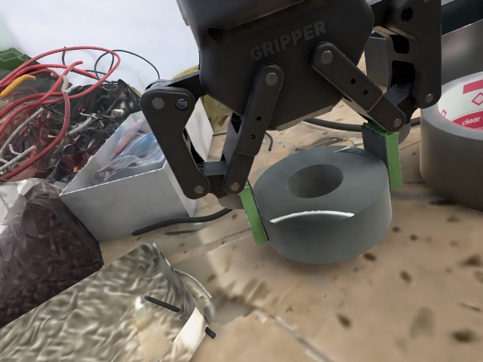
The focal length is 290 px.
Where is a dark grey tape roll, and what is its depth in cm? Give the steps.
Location: (342, 211)
Opposite edges: (262, 222), (389, 187)
Size in the image = √((389 - 262)² + (222 - 187)²) = 132 px
Actual size ≈ 6.9 cm
Distance = focal length · actual size / size in the image = 290 · 6.9 / 132 = 15.2 cm
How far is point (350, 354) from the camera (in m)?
0.138
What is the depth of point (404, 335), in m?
0.137
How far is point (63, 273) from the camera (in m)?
0.229
